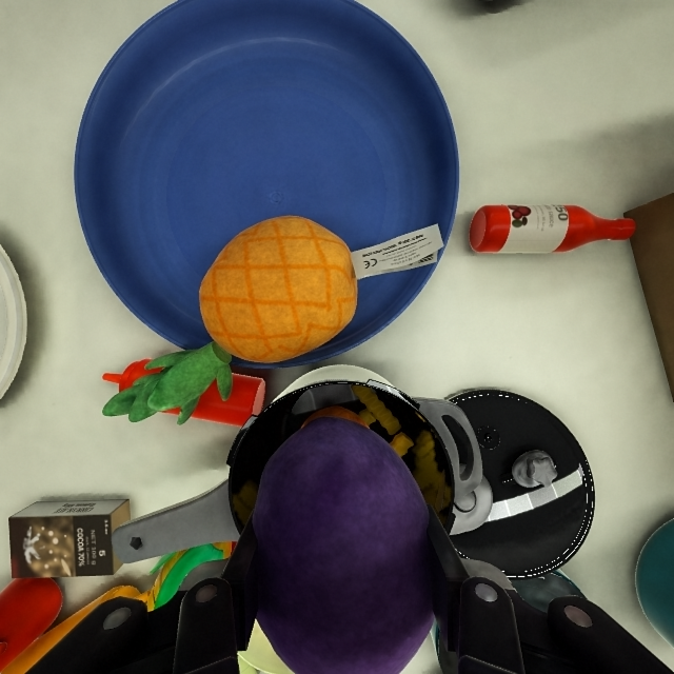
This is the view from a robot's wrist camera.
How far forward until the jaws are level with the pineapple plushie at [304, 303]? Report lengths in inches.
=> 1.3 inches
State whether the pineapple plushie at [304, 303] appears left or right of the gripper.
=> Left
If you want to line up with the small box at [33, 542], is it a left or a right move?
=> Left
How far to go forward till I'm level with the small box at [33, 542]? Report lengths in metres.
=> 0.091 metres
